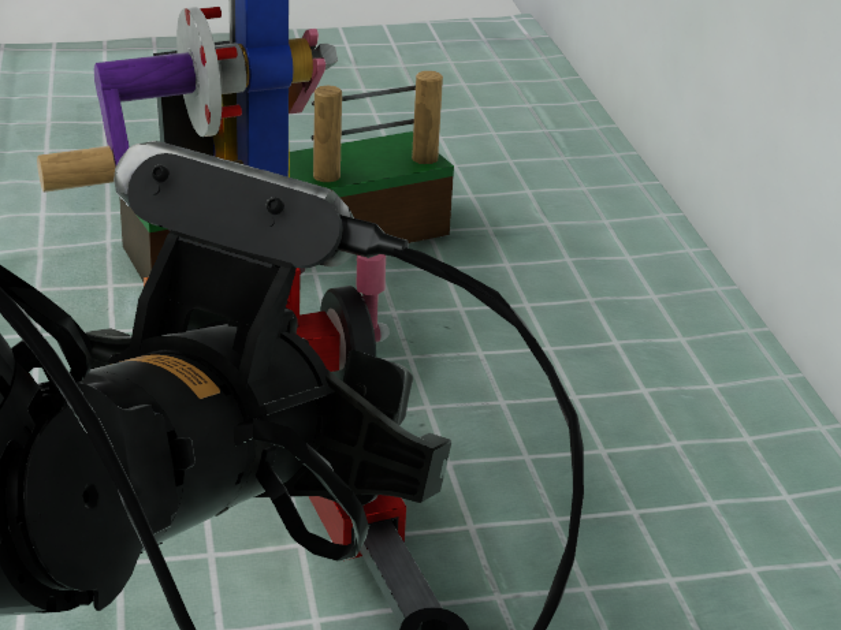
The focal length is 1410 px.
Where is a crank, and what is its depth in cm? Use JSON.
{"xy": [90, 170], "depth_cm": 59.9}
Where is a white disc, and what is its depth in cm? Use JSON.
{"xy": [207, 112], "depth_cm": 61.4}
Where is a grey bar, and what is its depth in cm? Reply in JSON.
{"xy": [386, 547], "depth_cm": 57.9}
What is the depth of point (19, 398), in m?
0.347
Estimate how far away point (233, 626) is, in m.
0.577
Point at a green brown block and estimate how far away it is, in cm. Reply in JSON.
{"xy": [405, 196], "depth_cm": 85.1}
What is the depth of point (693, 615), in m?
0.596
